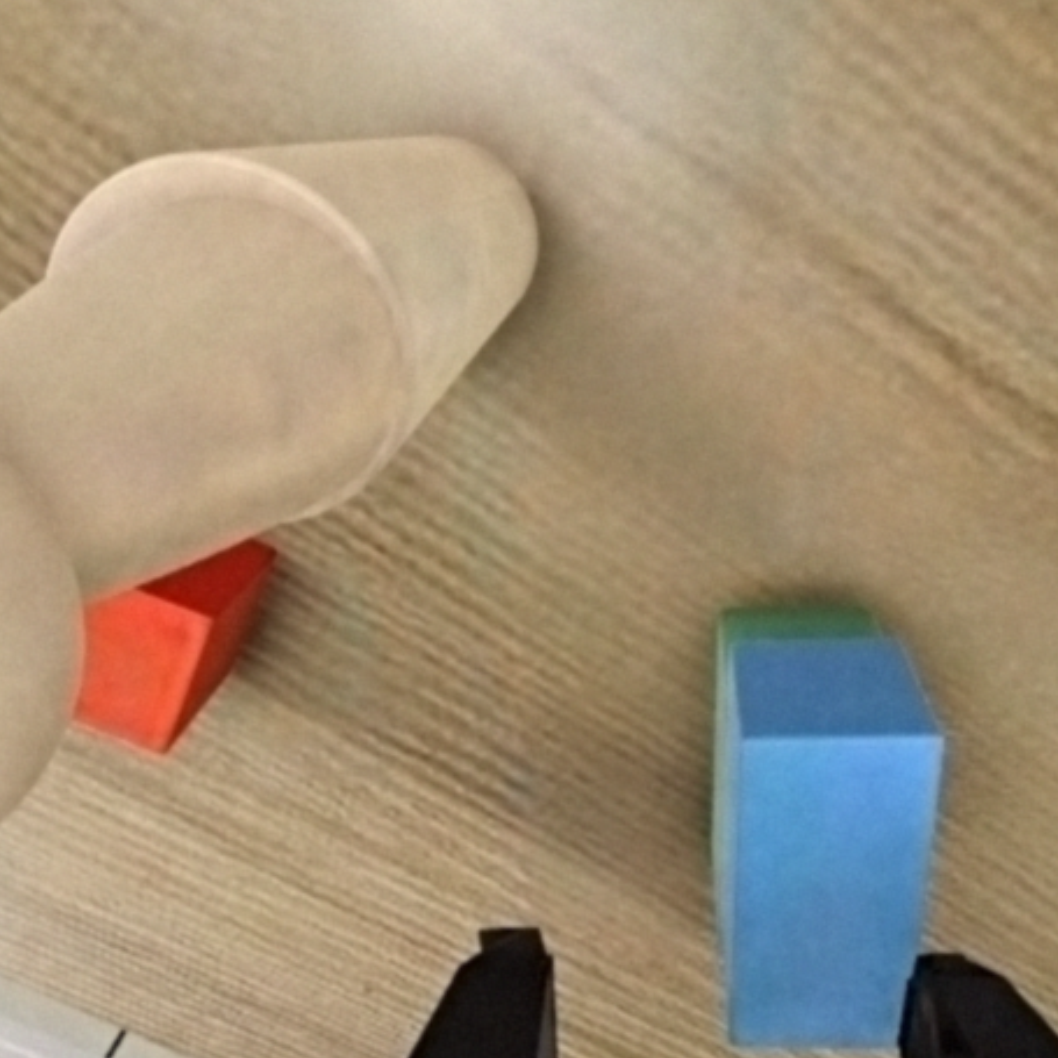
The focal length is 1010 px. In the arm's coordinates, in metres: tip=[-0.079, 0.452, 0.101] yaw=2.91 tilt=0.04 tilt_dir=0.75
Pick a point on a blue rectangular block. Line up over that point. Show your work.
Blue rectangular block: at (842, 870)
Where the gripper would land: (708, 726)
Error right in the image ≈ 0.016 m
Error up in the image ≈ 0.013 m (measured in the arm's xy plane; from this camera angle, the point appears below the landing spot)
Image right, in the arm's axes = (cos(yaw), sin(yaw)) = (cos(2.91), sin(2.91)) = (-0.973, 0.230)
Image up, in the arm's axes = (-sin(yaw), cos(yaw)) = (-0.230, -0.973)
Move = error right × image right + error up × image up = 0.016 × (-0.973, 0.230) + 0.013 × (-0.230, -0.973) = (-0.019, -0.009) m
Goal = tip + move = (-0.079, 0.452) + (-0.019, -0.009) = (-0.098, 0.443) m
Length of the move = √((-0.019)² + (-0.009)²) = 0.021 m
Lined up to begin with (within 0.02 m)? 0.021 ≥ 0.02, so no
